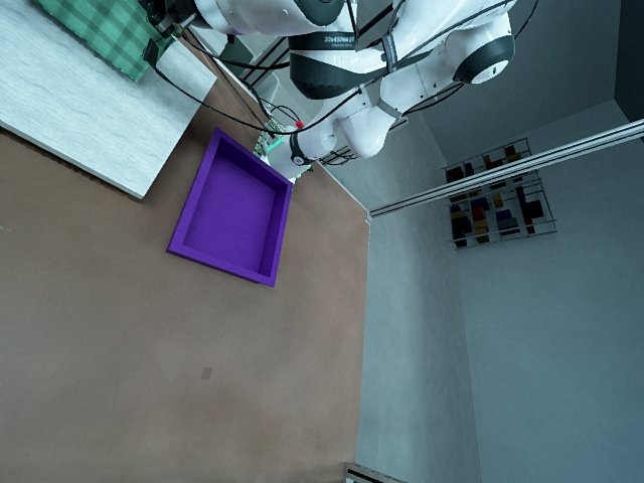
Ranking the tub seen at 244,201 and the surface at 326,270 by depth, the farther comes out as the surface at 326,270.
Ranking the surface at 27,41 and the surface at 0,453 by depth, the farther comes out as the surface at 27,41.
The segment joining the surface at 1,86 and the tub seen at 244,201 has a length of 20.1 in.
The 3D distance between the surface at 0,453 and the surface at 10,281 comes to 10.3 in.
